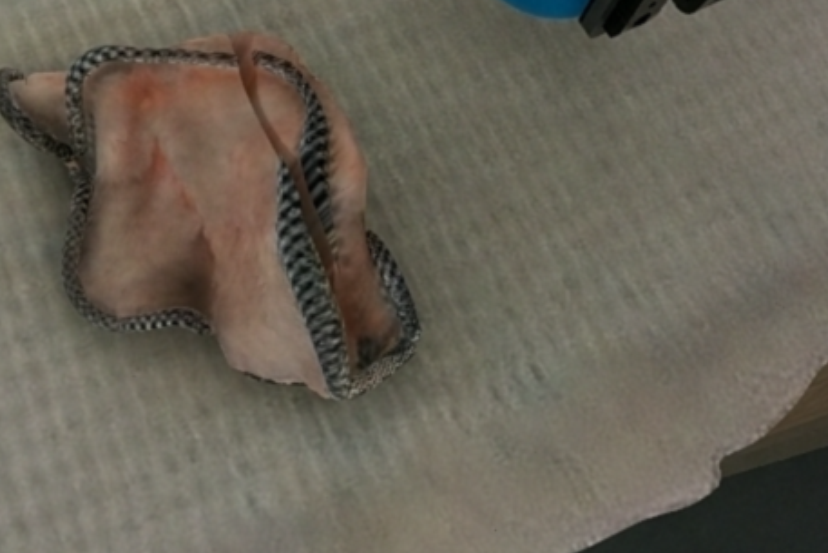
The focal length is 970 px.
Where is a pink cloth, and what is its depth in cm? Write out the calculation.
Pixel: (176, 229)
Edge pixels: (148, 47), (274, 384)
Apparent span = √((274 − 148)² + (384 − 47)²) = 360 px
Real span ≈ 10.6 cm
Distance from the camera = focal length × real span / apparent span = 970 × 10.6 / 360 = 28.6 cm
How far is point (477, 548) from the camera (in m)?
0.310
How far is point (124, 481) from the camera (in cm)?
30.7
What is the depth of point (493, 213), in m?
0.347
